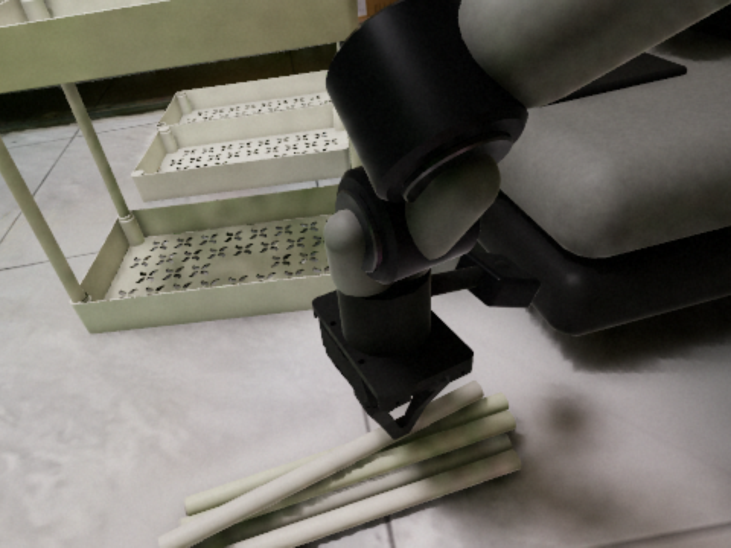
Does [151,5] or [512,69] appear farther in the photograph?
[151,5]

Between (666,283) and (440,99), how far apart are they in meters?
0.34

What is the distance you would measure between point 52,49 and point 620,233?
0.46 metres

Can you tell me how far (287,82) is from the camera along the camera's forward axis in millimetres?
1106

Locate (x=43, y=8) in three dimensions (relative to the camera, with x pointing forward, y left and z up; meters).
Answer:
(0.530, 0.342, 0.282)

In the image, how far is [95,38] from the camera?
15.42 inches

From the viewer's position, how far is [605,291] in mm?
428

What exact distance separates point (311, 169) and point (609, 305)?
1.640 ft

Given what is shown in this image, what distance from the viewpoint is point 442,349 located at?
319 millimetres

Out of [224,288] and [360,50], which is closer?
[360,50]

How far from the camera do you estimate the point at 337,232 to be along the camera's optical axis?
238 mm

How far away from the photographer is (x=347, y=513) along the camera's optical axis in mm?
380

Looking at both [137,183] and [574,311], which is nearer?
[574,311]

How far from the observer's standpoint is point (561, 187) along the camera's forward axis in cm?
41.2

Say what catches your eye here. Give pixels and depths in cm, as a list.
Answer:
- cream plastic tray [306, 89]: 111.8 cm
- cream plastic pole [325, 469]: 38.2 cm

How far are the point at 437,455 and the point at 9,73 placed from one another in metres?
0.46

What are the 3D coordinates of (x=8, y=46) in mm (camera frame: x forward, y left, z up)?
(387, 279, 178)

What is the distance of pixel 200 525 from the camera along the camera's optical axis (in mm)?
353
